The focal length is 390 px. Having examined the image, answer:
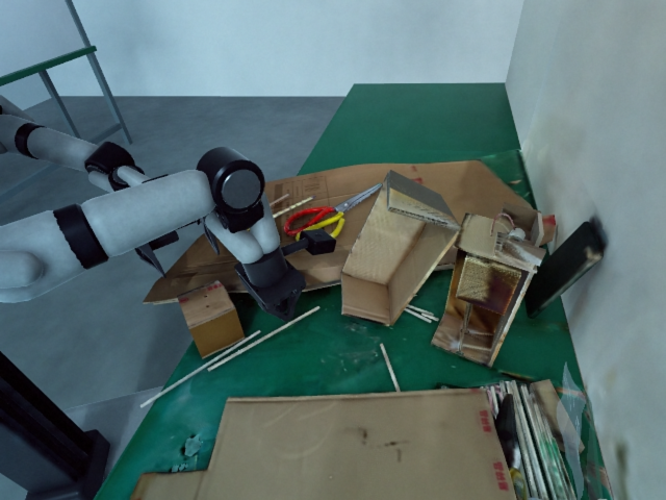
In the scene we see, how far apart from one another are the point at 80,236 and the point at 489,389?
0.515 metres

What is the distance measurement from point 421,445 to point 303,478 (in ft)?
0.466

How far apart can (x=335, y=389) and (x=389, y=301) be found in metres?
0.174

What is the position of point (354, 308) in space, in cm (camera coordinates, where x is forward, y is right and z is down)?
(61.4, 3.4, 9.3)

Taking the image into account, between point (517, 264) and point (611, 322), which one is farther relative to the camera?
point (611, 322)

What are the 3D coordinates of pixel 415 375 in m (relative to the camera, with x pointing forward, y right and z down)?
(0.550, 0.117, 0.178)

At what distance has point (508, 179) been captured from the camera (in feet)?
3.060

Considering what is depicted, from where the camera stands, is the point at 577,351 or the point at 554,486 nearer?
the point at 554,486

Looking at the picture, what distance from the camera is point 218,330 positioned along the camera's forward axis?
58.7 centimetres

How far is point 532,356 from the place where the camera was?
1.832ft

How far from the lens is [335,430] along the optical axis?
0.484 meters

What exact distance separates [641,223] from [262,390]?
1.677ft

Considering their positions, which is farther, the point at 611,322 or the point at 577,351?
the point at 577,351

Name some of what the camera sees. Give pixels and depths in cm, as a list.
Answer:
- clear plastic bag [586,450]: 39.1 cm
- open brown cardboard box [409,238]: 59.9 cm
- small brown cardboard box [219,309]: 58.0 cm
- black rectangular slab [565,275]: 55.6 cm
- scissors [357,199]: 80.3 cm

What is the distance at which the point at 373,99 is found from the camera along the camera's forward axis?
4.721 ft

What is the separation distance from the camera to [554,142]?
77.2 cm

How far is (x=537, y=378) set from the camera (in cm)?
53.2

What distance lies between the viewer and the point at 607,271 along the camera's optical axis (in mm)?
492
